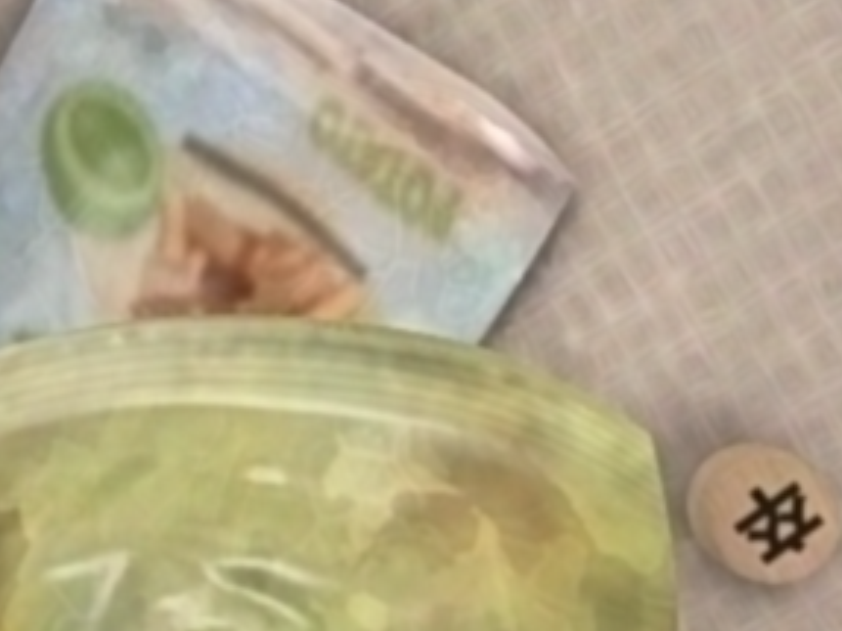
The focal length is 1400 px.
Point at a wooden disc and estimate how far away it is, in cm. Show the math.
Pixel: (773, 544)
Edges: (722, 563), (815, 469)
Apparent span = √((815 - 722)² + (563 - 469)²) = 132 px
Actual span ≈ 2.4 cm
Depth = focal length · actual span / apparent span = 1400 · 2.4 / 132 = 25.5 cm
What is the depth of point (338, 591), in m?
0.160
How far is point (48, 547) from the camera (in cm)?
16.7
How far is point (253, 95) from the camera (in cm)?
27.5
